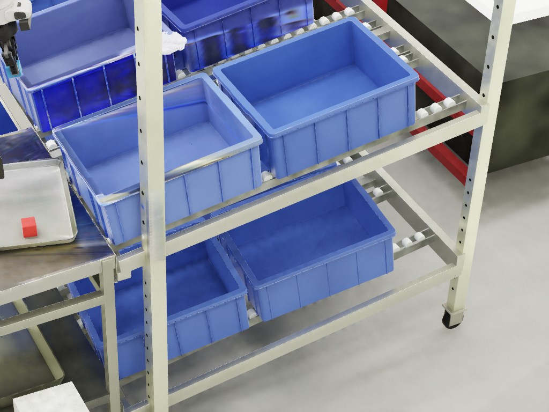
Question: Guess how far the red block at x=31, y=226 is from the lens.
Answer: 3.40m.

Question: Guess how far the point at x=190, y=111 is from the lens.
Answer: 3.73m.

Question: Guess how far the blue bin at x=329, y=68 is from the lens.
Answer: 3.90m.

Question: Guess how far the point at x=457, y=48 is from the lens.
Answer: 4.68m.

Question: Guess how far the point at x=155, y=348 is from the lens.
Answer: 3.60m.

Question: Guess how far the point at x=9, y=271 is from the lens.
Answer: 3.31m.

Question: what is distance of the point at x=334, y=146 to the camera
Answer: 3.59m.

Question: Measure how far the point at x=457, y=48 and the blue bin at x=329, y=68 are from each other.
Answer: 0.94m.

